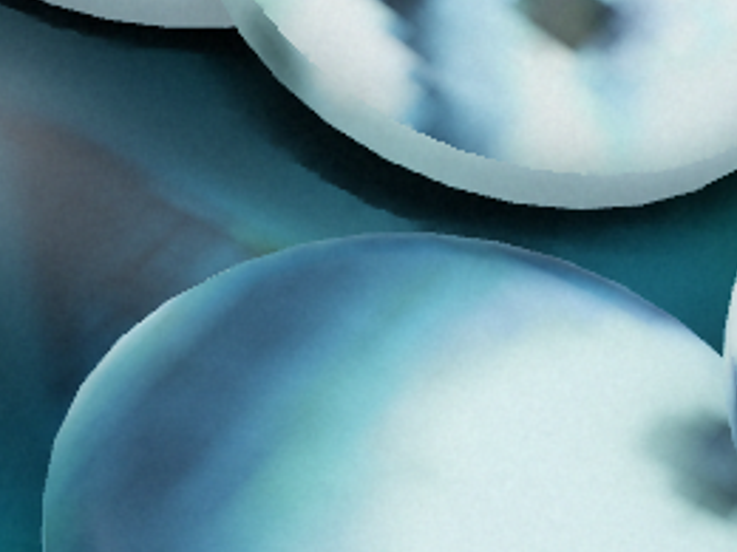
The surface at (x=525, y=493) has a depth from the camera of 319mm.
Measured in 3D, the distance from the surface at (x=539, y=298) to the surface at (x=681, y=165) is 37mm.
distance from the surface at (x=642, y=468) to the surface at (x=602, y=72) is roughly 62mm
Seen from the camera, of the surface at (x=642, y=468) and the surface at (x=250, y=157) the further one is the surface at (x=250, y=157).
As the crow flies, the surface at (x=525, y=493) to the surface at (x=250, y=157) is 75mm.
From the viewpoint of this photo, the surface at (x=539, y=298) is 340mm away.
